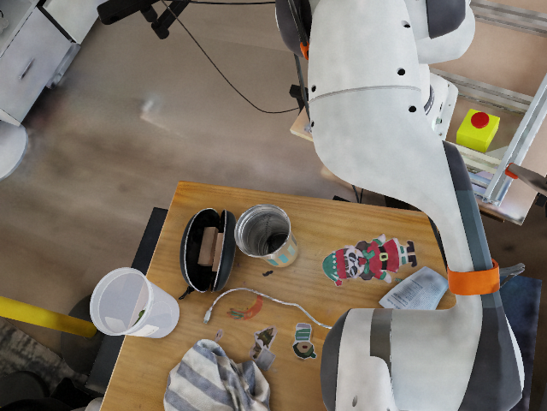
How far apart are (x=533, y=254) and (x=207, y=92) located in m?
1.579

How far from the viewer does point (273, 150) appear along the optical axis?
6.981ft

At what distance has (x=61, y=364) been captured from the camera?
2.011m

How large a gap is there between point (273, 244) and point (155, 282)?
25.4cm

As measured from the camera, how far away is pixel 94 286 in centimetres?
212.1

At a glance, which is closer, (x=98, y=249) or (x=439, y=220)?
(x=439, y=220)

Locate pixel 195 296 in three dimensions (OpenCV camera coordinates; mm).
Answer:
(-151, 176, 937)

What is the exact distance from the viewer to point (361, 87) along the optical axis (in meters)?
0.432

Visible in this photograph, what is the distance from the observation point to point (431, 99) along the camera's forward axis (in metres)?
1.010

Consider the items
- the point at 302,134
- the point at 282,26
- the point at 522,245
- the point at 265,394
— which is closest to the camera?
the point at 282,26

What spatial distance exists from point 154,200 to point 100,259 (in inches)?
13.90

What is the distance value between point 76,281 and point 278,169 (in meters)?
1.025

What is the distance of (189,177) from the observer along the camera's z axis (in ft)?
7.217

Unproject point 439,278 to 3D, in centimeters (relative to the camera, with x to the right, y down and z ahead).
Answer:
(27.7, 12.2, 80.8)

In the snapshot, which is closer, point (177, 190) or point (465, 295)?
point (465, 295)

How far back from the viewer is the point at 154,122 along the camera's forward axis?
7.830 ft

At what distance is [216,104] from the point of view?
2.318 m
